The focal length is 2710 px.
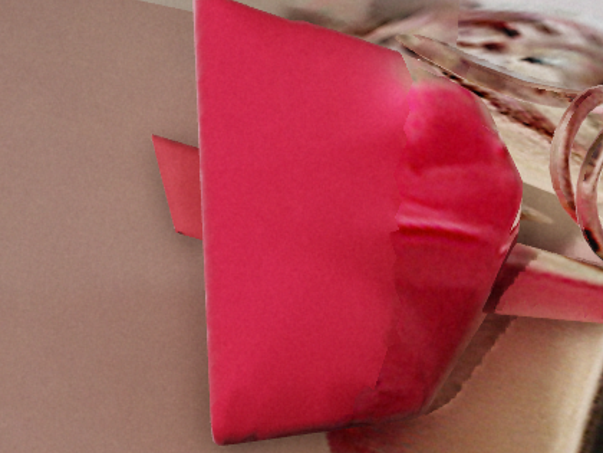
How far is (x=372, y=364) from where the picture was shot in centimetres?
84.4

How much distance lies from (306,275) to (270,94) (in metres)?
0.061

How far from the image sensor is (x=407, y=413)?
858mm

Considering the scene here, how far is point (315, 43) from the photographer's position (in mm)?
864

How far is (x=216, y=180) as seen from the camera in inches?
34.00

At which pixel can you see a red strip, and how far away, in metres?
(566, 279), 0.874 metres

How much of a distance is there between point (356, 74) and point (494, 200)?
2.32 inches

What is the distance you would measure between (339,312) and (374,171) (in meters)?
0.047

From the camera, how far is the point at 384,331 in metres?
0.843

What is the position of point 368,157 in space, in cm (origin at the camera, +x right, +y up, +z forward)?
(2.1, 2.2, 85.5)

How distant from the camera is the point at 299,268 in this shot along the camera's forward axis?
0.843 meters

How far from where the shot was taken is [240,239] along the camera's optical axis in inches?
33.54

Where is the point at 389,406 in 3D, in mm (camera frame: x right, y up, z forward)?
(28, -56, 852)

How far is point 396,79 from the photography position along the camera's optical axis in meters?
0.858

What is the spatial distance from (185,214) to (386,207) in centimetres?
7.8
